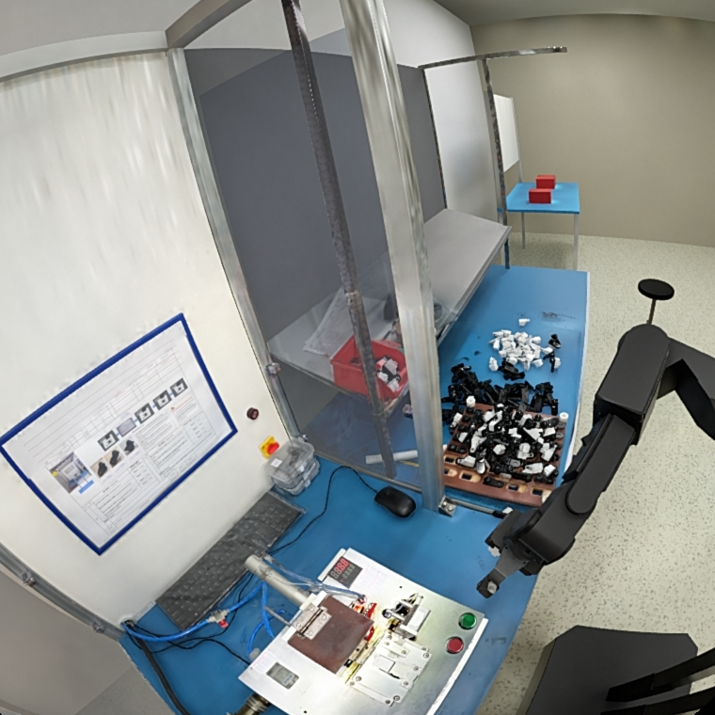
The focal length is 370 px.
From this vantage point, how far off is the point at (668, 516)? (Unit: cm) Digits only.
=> 130.1
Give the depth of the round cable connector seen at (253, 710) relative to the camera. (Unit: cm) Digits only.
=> 44.1
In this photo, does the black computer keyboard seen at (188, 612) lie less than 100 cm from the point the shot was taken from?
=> yes
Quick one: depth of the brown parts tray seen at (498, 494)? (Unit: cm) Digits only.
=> 81.1
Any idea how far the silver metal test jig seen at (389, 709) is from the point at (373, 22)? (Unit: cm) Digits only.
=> 98.1
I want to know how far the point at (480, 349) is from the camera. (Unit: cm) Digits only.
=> 137.4
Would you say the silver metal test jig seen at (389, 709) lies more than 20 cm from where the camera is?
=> yes
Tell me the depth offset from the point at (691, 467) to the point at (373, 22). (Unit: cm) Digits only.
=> -113.2
